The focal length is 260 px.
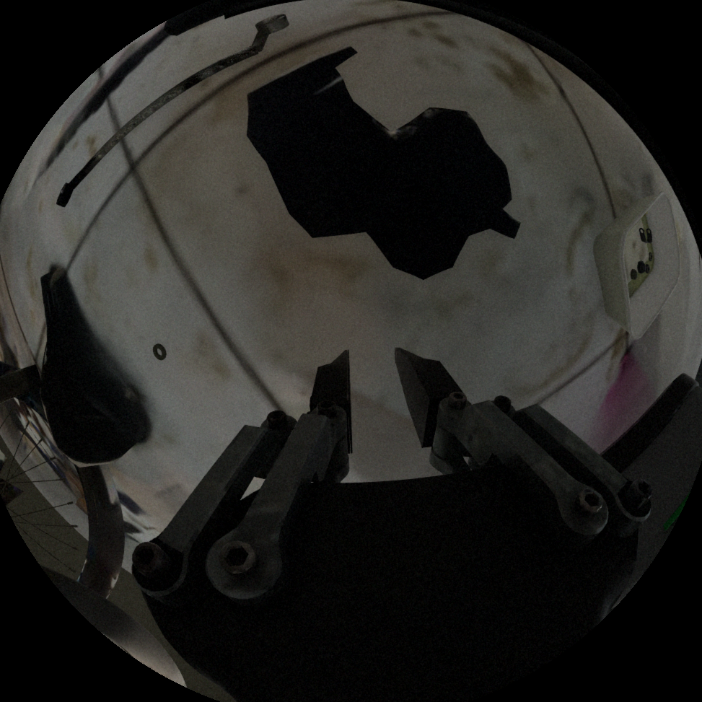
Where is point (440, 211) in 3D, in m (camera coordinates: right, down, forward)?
(0.065, -0.101, 0.161)

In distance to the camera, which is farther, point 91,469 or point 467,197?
point 91,469

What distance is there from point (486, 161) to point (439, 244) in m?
0.09

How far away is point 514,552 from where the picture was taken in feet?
0.09

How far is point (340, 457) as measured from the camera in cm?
6.8

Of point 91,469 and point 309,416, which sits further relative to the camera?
point 91,469

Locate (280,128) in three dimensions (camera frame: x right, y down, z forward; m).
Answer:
(-0.050, -0.160, 0.132)

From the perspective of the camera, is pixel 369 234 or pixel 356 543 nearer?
pixel 356 543

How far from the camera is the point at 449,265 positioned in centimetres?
18.0

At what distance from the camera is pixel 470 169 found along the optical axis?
0.14m

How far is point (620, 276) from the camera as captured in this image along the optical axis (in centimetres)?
14.1

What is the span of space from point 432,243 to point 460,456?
0.499 ft

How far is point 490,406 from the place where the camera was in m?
0.05

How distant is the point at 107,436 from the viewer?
0.20 metres

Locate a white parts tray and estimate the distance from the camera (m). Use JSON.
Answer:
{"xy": [619, 288], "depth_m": 0.151}

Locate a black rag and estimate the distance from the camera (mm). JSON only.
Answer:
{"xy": [346, 170], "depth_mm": 148}

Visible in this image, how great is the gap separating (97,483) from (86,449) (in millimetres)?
176

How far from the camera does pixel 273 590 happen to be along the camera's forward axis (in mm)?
21

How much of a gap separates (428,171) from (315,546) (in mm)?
207
